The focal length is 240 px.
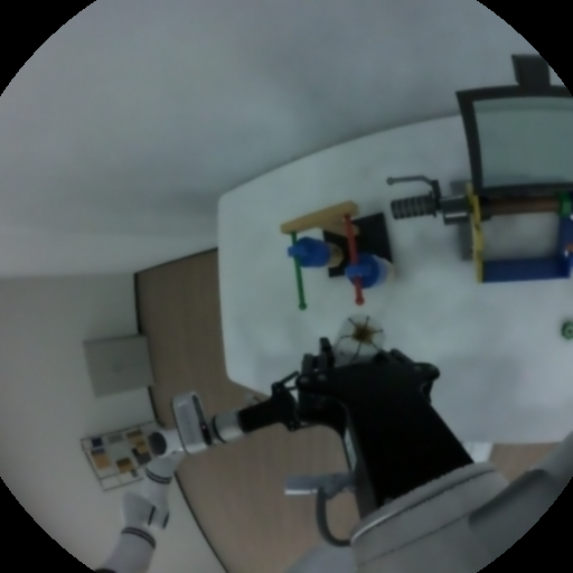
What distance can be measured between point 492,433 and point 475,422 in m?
0.050

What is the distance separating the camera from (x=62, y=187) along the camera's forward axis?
1.415 feet

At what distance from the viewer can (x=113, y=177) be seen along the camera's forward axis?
0.486 metres

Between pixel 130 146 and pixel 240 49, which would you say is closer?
pixel 240 49

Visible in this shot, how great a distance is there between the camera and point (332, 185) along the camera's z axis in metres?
0.455

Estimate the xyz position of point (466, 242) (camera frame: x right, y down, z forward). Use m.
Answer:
(0.277, -0.068, 0.288)

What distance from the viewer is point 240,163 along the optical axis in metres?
0.555

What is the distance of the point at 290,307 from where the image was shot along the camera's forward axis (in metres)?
0.543

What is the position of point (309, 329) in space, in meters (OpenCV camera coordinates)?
(0.050, 0.094, 0.511)

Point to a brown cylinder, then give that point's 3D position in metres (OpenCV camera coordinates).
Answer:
(524,205), at (0.225, -0.077, 0.133)

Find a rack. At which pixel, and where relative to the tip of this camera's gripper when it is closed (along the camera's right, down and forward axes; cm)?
(367, 231), offset (9.7, -15.1, 21.4)

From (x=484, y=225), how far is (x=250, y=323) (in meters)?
0.572

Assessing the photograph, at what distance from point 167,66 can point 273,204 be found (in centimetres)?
40.2

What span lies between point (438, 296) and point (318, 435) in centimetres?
145.5

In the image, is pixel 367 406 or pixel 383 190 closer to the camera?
pixel 367 406

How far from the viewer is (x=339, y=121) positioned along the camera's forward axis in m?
0.384

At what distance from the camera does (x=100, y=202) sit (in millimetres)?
615

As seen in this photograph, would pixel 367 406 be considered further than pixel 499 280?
No

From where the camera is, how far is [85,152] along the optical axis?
33.5cm
